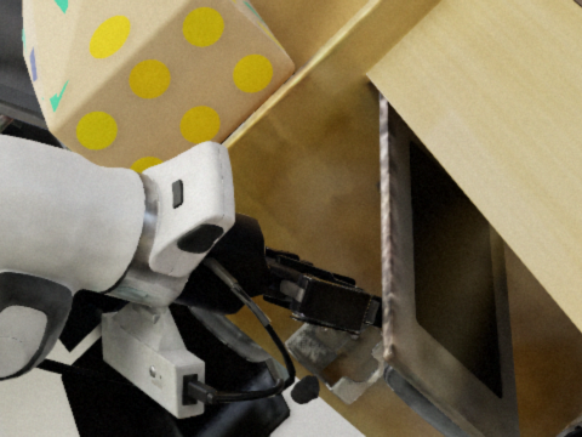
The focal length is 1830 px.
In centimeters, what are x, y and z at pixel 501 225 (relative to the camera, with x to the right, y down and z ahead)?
(14.3, 0.5, 124.4)

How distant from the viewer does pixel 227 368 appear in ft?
10.61

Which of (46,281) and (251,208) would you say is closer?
(46,281)

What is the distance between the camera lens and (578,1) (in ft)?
4.50

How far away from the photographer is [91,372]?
134.1 cm

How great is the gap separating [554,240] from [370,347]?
0.44m

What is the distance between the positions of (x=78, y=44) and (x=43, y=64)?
0.04 m

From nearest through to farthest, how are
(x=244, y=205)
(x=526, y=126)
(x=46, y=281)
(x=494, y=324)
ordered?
(x=46, y=281) < (x=526, y=126) < (x=494, y=324) < (x=244, y=205)

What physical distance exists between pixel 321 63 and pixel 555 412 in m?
0.44

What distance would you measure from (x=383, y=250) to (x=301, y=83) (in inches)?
7.87

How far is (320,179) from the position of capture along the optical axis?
1.53 m

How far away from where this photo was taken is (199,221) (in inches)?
47.38

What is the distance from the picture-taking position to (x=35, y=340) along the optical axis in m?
1.23

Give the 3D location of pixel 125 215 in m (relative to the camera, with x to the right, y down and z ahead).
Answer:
(-0.110, -0.002, 1.218)

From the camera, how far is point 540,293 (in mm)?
1640

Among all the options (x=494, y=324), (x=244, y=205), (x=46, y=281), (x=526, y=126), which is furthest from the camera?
(x=244, y=205)

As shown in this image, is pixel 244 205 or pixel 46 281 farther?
pixel 244 205

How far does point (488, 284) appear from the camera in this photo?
57.22 inches

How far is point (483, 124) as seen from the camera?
4.378 feet

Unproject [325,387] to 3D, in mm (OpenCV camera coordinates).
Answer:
(31, 150, 1620)

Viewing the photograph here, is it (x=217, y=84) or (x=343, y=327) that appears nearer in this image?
(x=343, y=327)

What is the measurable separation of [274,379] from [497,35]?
5.876 ft

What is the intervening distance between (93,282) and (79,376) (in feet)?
0.43
